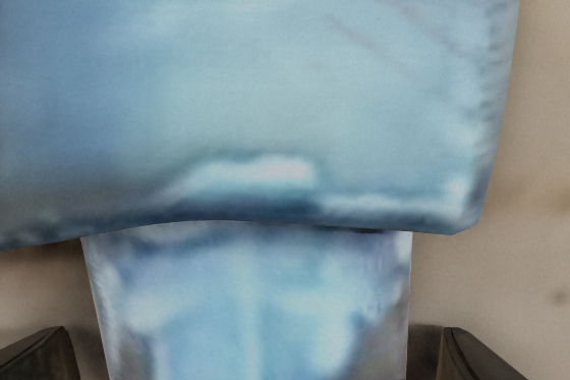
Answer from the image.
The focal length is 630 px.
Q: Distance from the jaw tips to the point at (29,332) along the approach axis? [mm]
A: 6 millimeters
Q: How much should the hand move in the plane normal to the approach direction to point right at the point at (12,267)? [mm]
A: left 37 millimeters; up 14 millimeters
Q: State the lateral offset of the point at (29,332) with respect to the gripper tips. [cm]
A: left 3.8 centimeters
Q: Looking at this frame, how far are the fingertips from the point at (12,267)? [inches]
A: 1.6 inches
